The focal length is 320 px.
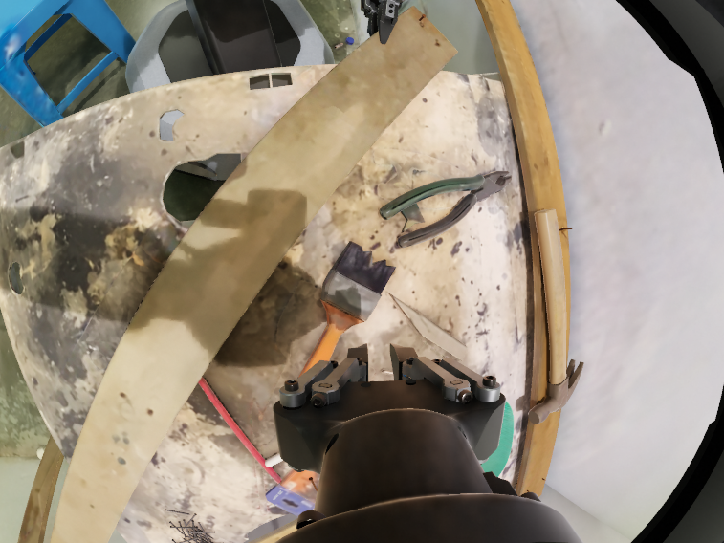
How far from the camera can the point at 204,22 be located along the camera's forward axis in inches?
15.65

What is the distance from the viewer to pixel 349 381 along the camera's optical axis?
0.140 m

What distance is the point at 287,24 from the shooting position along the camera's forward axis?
58.2 cm

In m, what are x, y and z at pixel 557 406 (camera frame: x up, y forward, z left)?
(-0.206, 0.389, -0.299)

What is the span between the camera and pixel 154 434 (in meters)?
0.241

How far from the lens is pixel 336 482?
62 millimetres

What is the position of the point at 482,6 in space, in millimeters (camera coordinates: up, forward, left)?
(412, 343, -187)

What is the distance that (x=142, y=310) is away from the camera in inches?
9.21

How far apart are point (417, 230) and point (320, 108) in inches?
6.41

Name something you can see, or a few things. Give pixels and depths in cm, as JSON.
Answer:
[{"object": "orange paintbrush", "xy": [356, 268], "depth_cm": 31.9}, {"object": "brown board", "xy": [53, 456], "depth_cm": 45.8}, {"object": "wood wedge", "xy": [450, 346], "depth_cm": 37.7}, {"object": "pliers", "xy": [482, 190], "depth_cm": 35.9}]

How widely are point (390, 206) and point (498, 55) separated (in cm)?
30.3

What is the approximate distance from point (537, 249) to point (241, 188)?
36.8 cm

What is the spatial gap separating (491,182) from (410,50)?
7.40 inches

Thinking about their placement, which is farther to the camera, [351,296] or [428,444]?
[351,296]

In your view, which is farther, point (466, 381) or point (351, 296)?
point (351, 296)

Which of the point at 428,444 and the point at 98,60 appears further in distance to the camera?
the point at 98,60

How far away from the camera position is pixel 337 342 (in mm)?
320

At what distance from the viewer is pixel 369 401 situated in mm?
117
